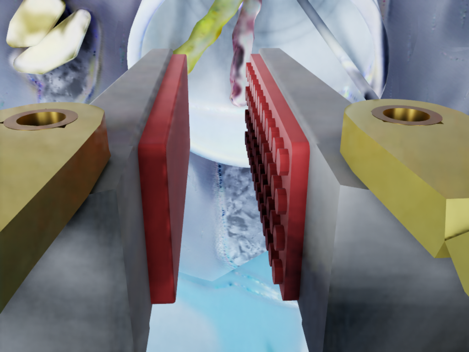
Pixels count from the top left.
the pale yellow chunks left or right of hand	left
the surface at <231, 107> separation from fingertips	3.3 inches
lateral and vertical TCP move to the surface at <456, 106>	5.0 inches to the right / 1.6 inches down
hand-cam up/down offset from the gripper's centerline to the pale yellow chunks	0.2 inches up
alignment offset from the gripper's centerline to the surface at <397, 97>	3.8 inches to the right / 1.4 inches down
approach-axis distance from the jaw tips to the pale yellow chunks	5.1 inches
